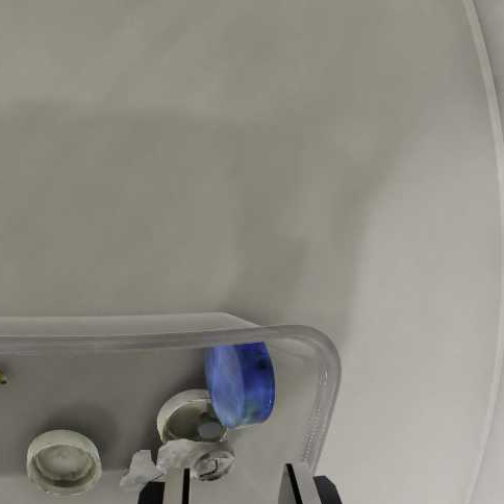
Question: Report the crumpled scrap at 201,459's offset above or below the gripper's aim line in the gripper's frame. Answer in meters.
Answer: 0.038 m down.

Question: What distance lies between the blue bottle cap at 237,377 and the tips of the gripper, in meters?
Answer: 0.036 m.

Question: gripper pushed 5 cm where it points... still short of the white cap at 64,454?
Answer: No.

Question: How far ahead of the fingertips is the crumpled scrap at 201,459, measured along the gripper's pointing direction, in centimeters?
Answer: 4.9 cm.

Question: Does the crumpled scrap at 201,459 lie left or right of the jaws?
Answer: Left.

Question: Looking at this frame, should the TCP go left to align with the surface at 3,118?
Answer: Yes.

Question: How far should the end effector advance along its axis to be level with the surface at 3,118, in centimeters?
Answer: 4.1 cm.

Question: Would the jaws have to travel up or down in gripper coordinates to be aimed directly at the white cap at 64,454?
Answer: Down.

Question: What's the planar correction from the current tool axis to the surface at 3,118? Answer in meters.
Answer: 0.078 m left, 0.108 m up.

